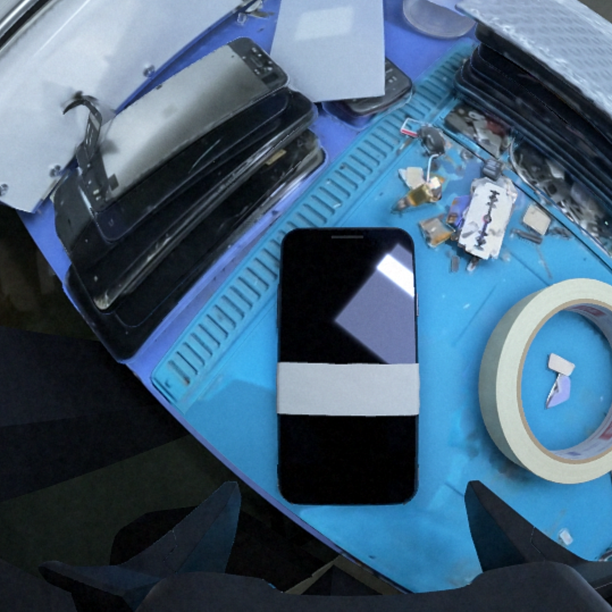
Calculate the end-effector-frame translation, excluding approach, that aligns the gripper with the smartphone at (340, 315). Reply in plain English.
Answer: Move 0.6 cm left and 4.8 cm up.
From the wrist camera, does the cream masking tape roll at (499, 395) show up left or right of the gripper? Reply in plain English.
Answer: Pretty sure it's right.
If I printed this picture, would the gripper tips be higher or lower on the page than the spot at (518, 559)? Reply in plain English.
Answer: The gripper tips are higher in the picture.
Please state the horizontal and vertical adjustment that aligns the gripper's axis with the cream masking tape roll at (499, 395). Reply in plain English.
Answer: It's 6.6 cm right and 2.1 cm up.
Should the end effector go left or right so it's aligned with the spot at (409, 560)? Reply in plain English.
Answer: Hmm, right.
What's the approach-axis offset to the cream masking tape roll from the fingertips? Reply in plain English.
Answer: The cream masking tape roll is 3.6 cm ahead.
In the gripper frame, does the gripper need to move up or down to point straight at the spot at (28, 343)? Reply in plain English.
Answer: You'd move down.
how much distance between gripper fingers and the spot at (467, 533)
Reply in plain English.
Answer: Roughly 9.0 cm.
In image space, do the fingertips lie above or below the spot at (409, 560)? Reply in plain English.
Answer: In the photo, the fingertips are above the spot at (409, 560).
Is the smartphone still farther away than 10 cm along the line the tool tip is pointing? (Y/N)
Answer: N.
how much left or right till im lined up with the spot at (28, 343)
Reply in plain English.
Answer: For the spot at (28, 343): 37.5 cm left.
